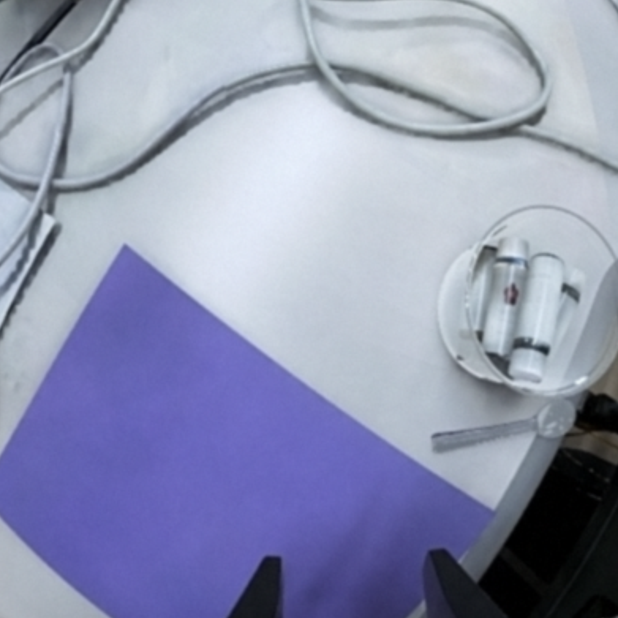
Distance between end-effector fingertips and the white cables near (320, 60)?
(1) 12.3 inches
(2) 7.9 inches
(1) 12.3 inches
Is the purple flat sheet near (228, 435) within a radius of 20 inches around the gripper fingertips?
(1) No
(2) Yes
(2) Yes
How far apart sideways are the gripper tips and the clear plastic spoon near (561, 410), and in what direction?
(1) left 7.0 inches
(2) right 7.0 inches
(2) right 7.0 inches
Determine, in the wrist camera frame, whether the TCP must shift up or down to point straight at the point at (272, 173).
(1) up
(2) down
(1) up
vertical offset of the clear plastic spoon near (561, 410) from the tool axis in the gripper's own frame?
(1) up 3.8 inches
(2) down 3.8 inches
(2) down 3.8 inches
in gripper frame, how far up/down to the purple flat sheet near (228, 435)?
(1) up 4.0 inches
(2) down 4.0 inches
(2) down 4.0 inches
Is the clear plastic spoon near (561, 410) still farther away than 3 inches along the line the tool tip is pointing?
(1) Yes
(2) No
(1) Yes
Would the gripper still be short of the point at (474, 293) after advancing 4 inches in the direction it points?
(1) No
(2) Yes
(2) Yes
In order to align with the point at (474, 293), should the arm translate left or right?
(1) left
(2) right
(2) right
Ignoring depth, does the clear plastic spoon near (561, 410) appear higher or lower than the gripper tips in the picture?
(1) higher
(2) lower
(1) higher
